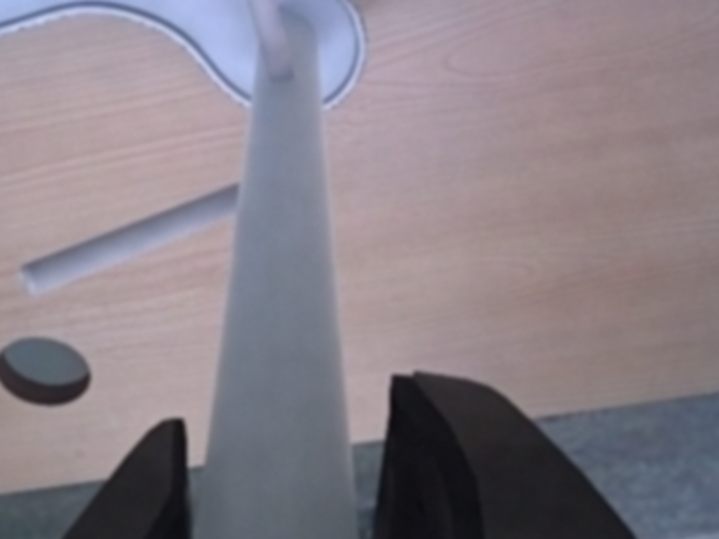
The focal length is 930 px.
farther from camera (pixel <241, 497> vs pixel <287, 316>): pixel <287, 316>
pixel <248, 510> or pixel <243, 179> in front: pixel <248, 510>
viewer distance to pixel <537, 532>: 8.6 cm
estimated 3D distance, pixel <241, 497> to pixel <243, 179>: 10.4 cm
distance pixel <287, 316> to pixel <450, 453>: 5.8 cm
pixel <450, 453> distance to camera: 9.1 cm
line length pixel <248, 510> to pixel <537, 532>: 3.7 cm
